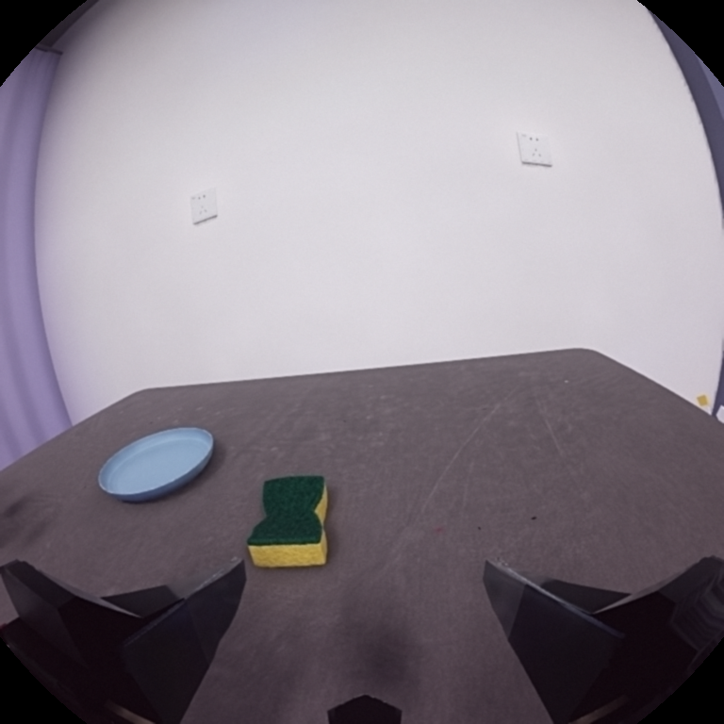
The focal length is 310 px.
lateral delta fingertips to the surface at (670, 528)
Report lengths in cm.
26.9 to the right
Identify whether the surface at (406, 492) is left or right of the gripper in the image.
right
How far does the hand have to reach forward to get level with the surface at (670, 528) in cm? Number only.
5.7
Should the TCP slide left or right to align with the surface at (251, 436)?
left
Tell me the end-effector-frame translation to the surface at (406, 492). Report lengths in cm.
4.5 to the right / 4.0 down / 21.2 forward
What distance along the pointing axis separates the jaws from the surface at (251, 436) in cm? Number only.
38.5
